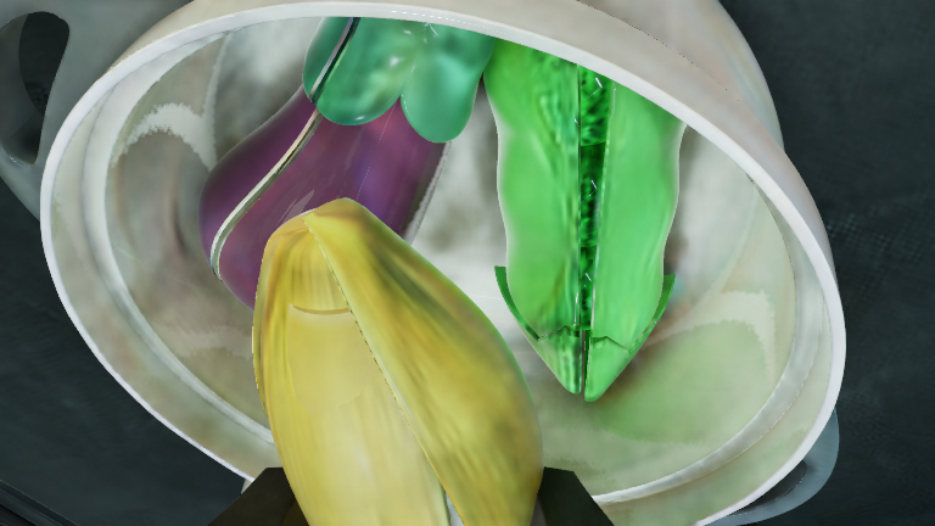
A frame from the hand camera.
Query: Does the toy pea pod at [639, 144] sit on the left-hand side of the gripper in this picture?
A. No
B. Yes
Result: A
Query: how far ahead of the gripper tips is the toy pea pod at [639, 144] along its axis
In cm, please.
Result: 3 cm
